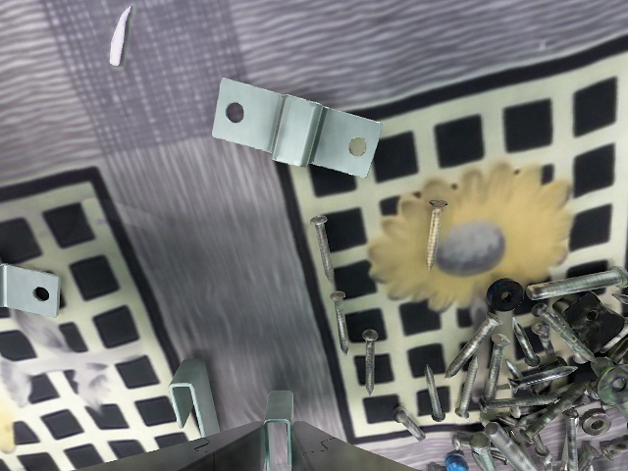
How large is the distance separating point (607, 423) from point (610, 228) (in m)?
0.082

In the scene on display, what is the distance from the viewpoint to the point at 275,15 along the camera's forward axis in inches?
3.82

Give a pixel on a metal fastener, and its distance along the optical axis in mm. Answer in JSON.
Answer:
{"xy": [441, 417], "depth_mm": 136}

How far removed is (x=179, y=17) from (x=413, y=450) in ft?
0.588

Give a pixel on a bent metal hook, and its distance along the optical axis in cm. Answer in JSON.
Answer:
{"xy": [285, 406], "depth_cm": 11.8}

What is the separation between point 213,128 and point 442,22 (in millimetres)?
71

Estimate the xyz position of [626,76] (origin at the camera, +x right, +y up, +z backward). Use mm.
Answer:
(91, 47, -102)

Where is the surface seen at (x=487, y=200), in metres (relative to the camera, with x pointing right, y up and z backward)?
(0.056, 0.011, -0.114)

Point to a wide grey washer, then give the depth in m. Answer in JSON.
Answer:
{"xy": [618, 370], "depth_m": 0.120}

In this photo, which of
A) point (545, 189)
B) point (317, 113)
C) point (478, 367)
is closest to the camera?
point (317, 113)

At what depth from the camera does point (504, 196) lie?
0.113 metres

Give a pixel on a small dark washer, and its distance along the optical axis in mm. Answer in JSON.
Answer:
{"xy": [510, 298], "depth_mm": 121}

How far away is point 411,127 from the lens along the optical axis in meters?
0.107

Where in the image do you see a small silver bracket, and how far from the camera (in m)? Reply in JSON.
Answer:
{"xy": [290, 143], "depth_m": 0.092}

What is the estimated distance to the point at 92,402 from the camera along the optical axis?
0.141 meters

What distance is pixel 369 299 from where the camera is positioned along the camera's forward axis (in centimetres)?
12.4

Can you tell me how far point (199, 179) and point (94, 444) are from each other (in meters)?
0.126

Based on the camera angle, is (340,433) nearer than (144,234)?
No

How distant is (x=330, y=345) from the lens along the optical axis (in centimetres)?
13.0

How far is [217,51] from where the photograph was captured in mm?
100

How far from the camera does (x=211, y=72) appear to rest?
102 millimetres

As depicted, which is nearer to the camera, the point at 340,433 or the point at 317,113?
the point at 317,113
